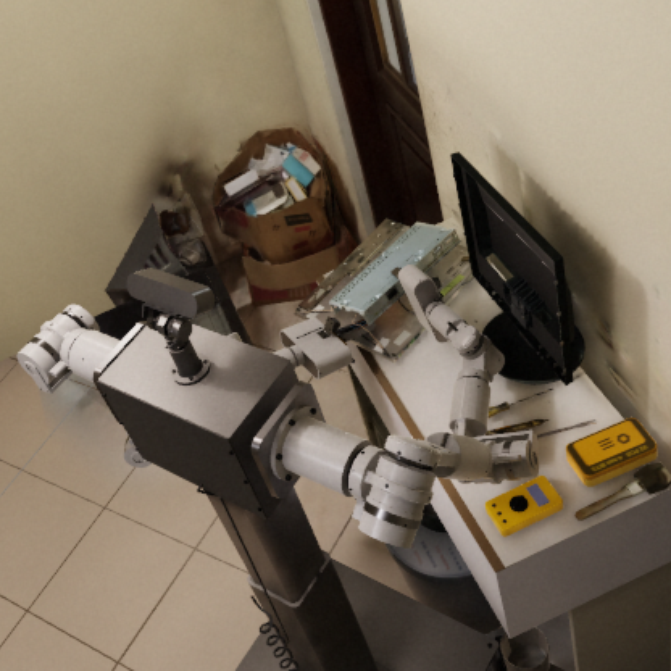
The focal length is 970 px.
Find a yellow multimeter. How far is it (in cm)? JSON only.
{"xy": [520, 515], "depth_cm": 175.7}
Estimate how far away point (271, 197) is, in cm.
363.7
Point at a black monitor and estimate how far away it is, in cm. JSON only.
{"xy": [529, 357], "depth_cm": 201.5}
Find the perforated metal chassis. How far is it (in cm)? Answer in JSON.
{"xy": [421, 254], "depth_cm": 221.1}
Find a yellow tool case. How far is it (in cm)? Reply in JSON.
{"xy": [599, 465], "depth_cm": 177.3}
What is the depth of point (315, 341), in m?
2.114
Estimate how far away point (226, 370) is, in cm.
161.9
